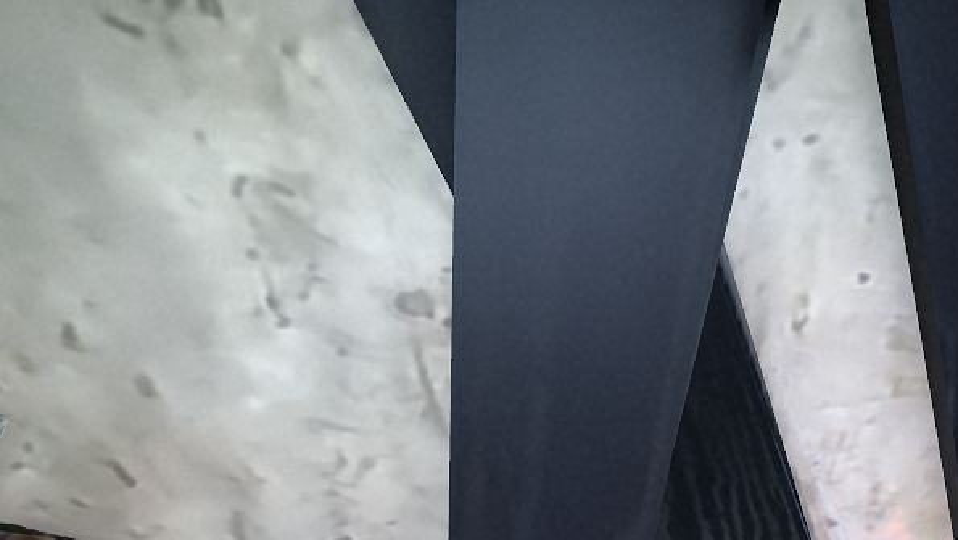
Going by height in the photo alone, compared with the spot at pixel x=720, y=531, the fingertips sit higher.
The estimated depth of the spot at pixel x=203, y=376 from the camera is 24.3 cm.
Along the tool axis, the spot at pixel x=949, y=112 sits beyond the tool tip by 11.5 cm.
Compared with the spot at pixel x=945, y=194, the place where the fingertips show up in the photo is lower.
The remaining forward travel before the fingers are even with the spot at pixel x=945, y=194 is 11.5 cm.
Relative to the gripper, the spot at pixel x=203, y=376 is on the left.
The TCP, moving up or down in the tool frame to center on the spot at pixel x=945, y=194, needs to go 2.8 cm down.
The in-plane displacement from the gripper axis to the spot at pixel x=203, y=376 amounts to 8.8 cm to the left and 9.5 cm down.
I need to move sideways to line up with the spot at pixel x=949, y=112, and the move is 10.3 cm to the right.
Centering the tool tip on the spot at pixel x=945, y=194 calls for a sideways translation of 10.8 cm to the right.
